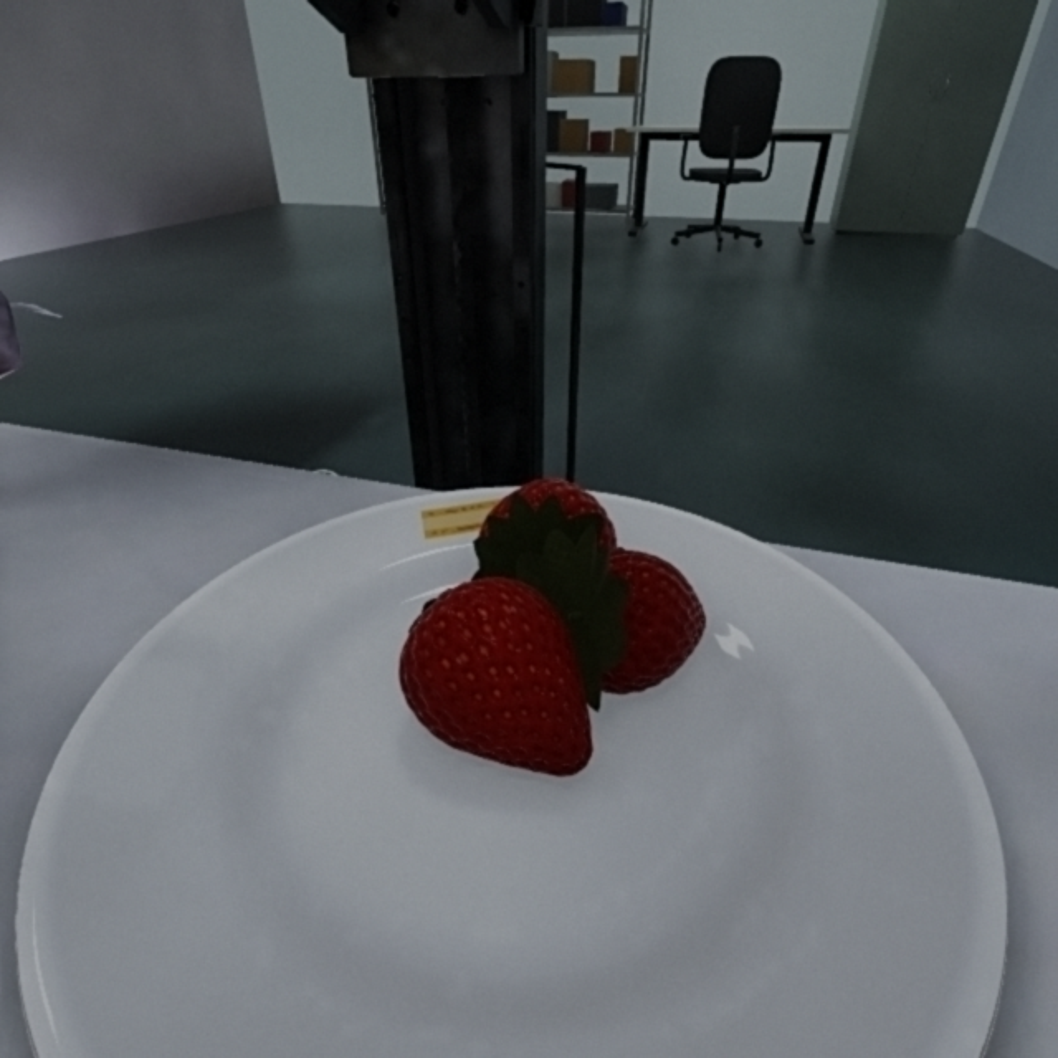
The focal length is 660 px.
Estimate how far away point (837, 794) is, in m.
0.108
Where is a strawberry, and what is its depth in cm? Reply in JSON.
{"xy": [604, 594], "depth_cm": 12.0}
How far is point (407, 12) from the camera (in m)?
0.482
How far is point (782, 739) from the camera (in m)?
0.122
